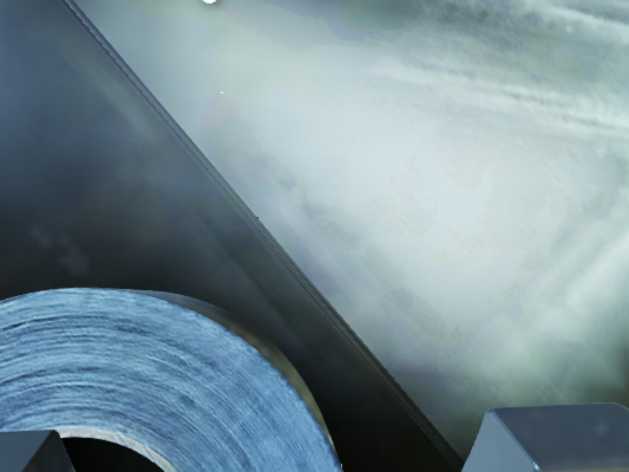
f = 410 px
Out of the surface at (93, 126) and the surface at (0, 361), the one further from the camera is the surface at (93, 126).
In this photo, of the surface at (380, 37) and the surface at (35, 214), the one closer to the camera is the surface at (35, 214).
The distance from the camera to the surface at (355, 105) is 8.2 inches.
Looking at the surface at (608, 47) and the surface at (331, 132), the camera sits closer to the surface at (331, 132).
